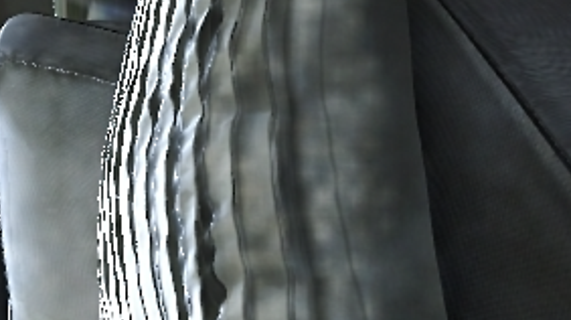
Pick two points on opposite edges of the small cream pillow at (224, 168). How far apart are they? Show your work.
Real size ≈ 14.0 cm
Edges: (99, 186), (421, 142)
Size in the image = √((421 - 99)² + (186 - 142)²) = 325 px
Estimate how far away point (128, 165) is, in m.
0.26
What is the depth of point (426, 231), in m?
0.26
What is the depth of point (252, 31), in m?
0.26
